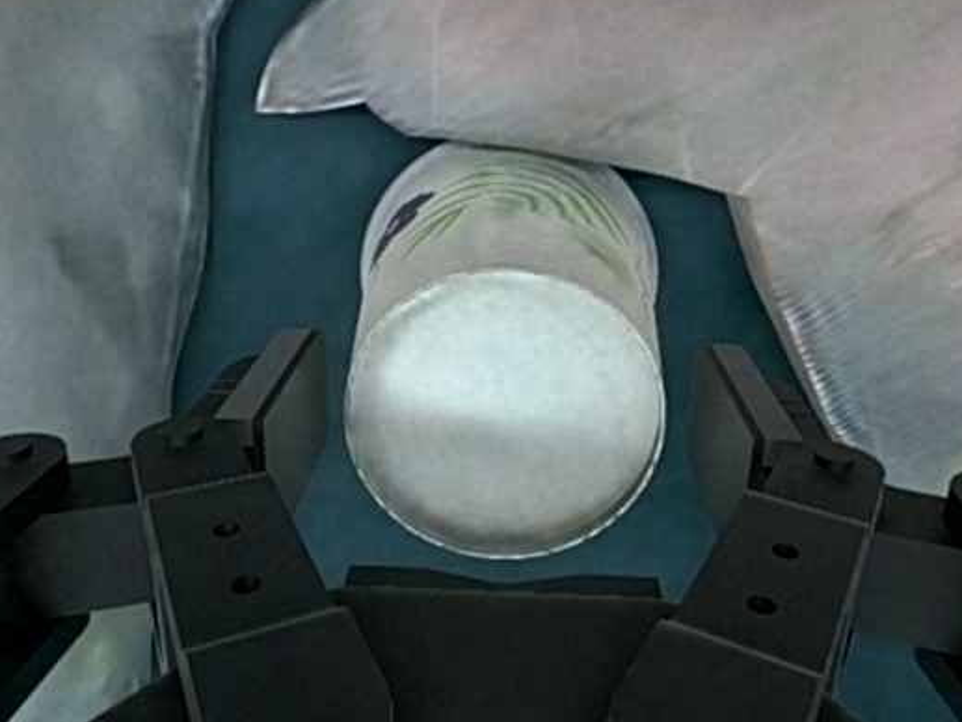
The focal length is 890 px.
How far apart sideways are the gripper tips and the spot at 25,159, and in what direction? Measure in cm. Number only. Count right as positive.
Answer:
-9.6
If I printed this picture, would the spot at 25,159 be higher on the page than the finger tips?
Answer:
yes
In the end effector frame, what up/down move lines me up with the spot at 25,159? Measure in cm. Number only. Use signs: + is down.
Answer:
-3.4
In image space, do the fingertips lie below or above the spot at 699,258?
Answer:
below
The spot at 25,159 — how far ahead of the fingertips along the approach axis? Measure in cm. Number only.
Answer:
3.3
